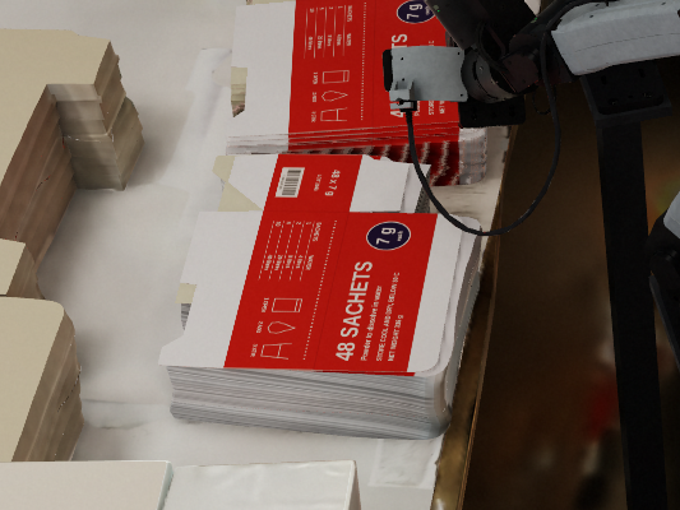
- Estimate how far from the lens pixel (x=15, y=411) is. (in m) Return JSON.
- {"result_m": 2.94}
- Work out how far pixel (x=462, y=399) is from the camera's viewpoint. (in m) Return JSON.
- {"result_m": 3.09}
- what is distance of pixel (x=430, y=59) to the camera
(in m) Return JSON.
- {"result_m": 3.10}
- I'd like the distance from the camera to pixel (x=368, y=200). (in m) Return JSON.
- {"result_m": 3.19}
